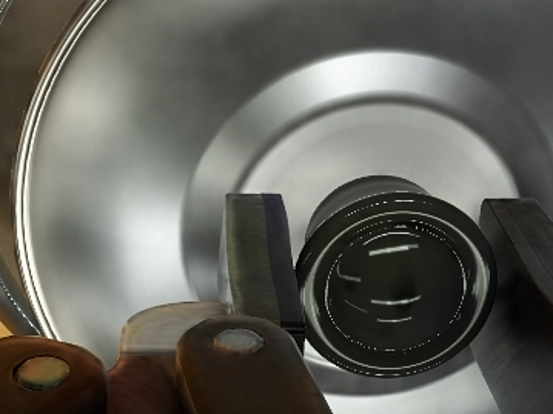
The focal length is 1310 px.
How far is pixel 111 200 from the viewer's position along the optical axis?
17.2cm

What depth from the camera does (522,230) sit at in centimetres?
16.1

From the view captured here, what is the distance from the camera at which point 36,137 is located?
0.560ft

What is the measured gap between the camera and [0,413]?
11.2 centimetres

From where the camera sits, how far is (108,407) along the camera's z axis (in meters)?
0.124

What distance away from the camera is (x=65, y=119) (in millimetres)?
169

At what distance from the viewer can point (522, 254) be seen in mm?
155

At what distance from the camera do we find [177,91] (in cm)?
16.6

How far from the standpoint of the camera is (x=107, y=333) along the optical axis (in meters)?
0.181
